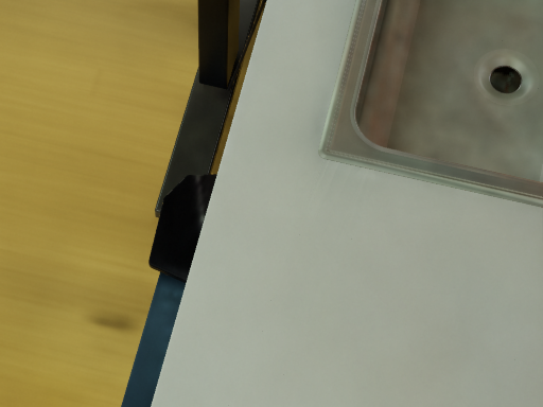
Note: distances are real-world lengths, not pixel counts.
Point (66, 223) is how far from point (47, 165)? -> Roughly 0.12 meters.
Estimate depth: point (542, 146). -> Roughly 2.15 meters.
How far away does point (66, 223) sit from the point where this was shot? -> Roughly 2.90 meters.
